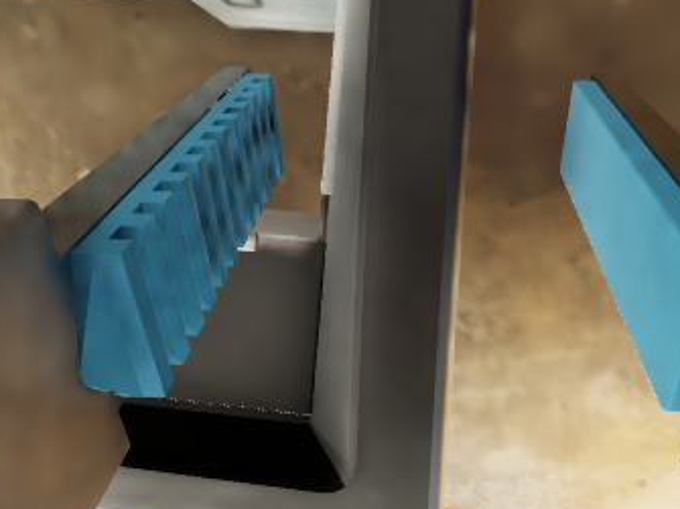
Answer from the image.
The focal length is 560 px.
**Question:** Depth estimate for point (169, 120), please.
**Answer:** approx. 68 millimeters

**Question:** Camera-to-point (331, 286) range?
**Answer:** approx. 93 millimeters

**Question:** Out of point (210, 394) and point (435, 98), which is closer in?
**Answer:** point (435, 98)

**Question:** Distance of point (372, 86) from the lens?
**Answer:** approx. 76 millimeters

**Question:** How far apart, point to point, are point (447, 357) and point (260, 495)?
**Answer:** approx. 37 millimeters

**Question:** What's the depth of point (260, 495) in this frame?
**Answer:** approx. 93 millimeters

